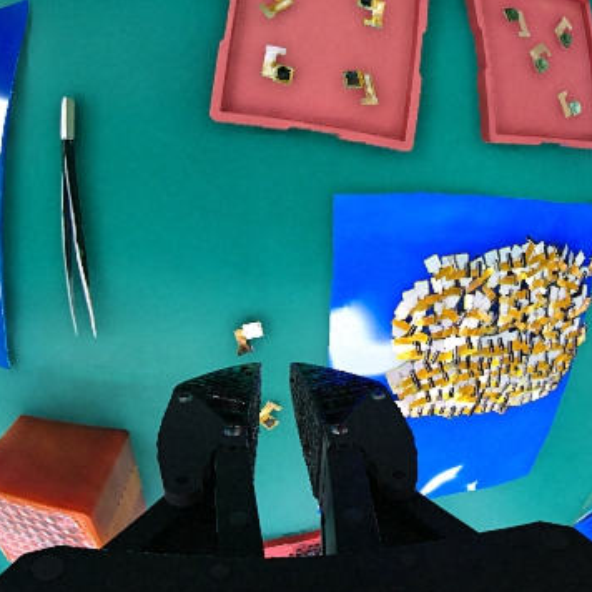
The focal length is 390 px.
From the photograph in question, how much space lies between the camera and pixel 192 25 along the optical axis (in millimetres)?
154

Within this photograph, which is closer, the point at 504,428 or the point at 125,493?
the point at 125,493

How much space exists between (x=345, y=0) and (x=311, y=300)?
0.512 feet

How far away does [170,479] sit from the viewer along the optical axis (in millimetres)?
76

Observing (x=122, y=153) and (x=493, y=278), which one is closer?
(x=122, y=153)

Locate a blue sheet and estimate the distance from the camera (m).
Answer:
[488,391], 0.240 m

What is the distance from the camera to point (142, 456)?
0.238 m

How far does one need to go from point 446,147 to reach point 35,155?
0.720ft

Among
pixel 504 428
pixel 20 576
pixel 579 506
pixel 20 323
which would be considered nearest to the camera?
pixel 20 576

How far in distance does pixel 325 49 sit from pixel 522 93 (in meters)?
0.115

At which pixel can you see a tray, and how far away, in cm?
[524, 112], 17.9 cm

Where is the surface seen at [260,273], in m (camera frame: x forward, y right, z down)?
(0.202, -0.018, -0.012)

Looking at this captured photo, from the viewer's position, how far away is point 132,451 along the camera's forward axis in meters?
0.231

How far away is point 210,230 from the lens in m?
0.191

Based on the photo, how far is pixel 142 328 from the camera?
20.6 cm

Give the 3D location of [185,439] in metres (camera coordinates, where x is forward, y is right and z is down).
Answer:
(0.092, -0.027, 0.037)

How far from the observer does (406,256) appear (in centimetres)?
20.4

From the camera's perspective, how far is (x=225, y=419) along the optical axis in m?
0.104

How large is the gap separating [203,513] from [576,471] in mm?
403
